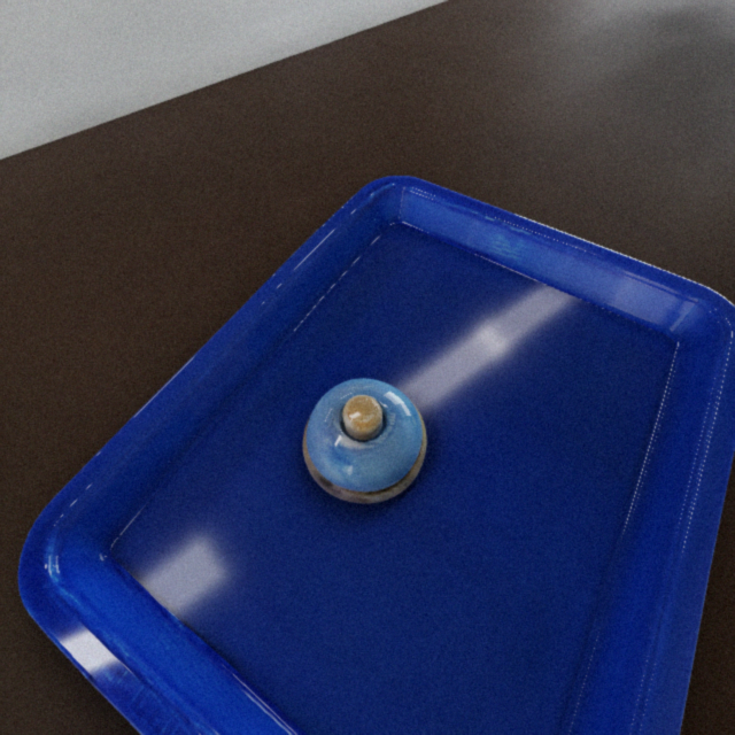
is the light blue domed disc @ <345, 438> further away than 0.38 m from cam
(Y/N)
N
What distance is the point at <693, 146> from the camera at?
In camera coordinates, the point at <693, 146> has a depth of 0.358 m.
Could you tell me how far apart the light blue domed disc @ <345, 438> and the point at <693, 146> really are?
The vector from the light blue domed disc @ <345, 438> to the point at <693, 146> has a length of 0.422 m.
What's the straight distance from the point at <237, 637> over to the point at <25, 323>?
Measured in 3D, the distance from the point at <237, 637> to the point at <25, 323> is 0.249 m.
Estimate the camera's range to the point at <25, 323>.
The estimated depth of the point at <25, 323> from the camera is 0.269 m.
What depth does the camera see the point at <237, 637> at?
The point at <237, 637> sits 0.177 m from the camera.
